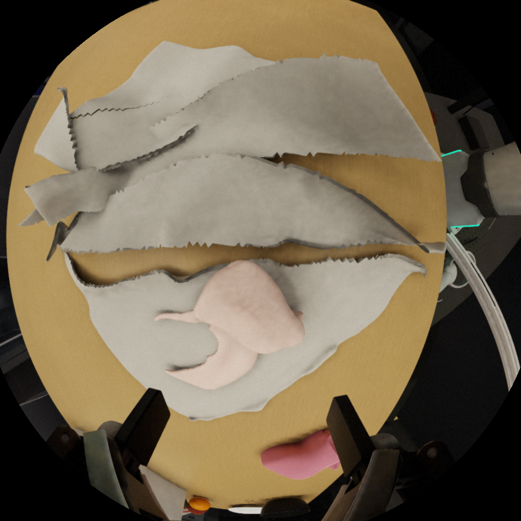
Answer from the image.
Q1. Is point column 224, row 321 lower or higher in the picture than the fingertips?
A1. higher

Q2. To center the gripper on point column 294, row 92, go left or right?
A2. right

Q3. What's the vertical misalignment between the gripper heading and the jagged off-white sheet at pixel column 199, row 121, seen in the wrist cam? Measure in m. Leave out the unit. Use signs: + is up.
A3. +0.196

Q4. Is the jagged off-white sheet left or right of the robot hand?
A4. left

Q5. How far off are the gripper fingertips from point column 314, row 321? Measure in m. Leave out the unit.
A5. 0.121

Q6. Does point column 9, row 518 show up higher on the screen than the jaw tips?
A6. no

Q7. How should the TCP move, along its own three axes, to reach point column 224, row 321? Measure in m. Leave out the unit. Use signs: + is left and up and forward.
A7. [+0.024, +0.012, +0.074]

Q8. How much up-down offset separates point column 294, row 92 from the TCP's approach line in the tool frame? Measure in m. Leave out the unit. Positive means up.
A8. +0.192

